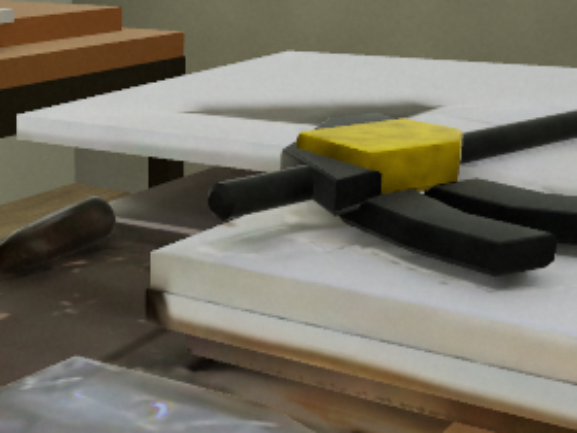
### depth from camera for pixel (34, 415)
The range from the camera to pixel (34, 415) is 398mm.

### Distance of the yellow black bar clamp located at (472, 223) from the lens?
The camera sees the yellow black bar clamp located at (472, 223) at a depth of 426mm.

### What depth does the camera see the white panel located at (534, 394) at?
The estimated depth of the white panel located at (534, 394) from the camera is 375mm.

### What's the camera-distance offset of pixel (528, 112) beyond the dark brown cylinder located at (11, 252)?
Pixel (528, 112) is more remote from the camera than the dark brown cylinder located at (11, 252) by 118mm.

